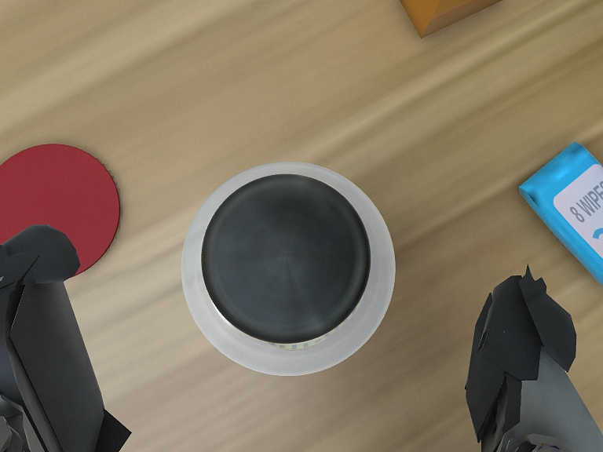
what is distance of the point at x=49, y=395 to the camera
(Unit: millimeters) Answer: 93 mm or so.
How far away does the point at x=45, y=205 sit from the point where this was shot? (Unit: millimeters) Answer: The depth is 353 mm.
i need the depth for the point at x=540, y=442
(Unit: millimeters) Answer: Looks like 79 mm.
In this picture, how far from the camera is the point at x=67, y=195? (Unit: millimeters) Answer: Around 354 mm.
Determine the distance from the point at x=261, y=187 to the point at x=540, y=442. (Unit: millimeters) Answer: About 78 mm.
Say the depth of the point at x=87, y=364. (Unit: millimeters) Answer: I'd say 118 mm.
